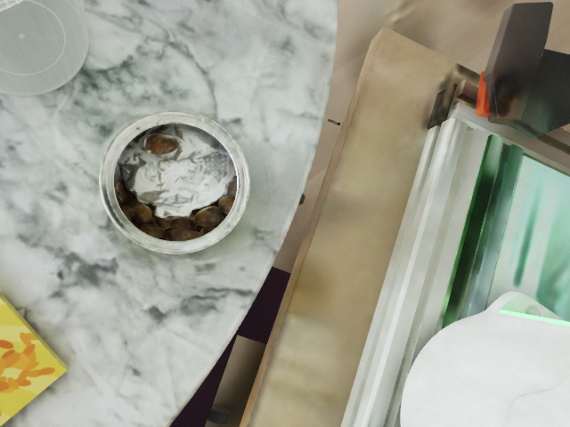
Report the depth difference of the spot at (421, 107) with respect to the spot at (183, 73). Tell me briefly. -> 8.0 centimeters.
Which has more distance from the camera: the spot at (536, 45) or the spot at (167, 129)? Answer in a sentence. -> The spot at (536, 45) is further away.
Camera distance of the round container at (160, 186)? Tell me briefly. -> 27.1 centimeters or so.
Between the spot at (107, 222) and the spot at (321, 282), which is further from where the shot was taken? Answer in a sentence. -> I'd go with the spot at (321, 282).
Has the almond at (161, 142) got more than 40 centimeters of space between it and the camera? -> No
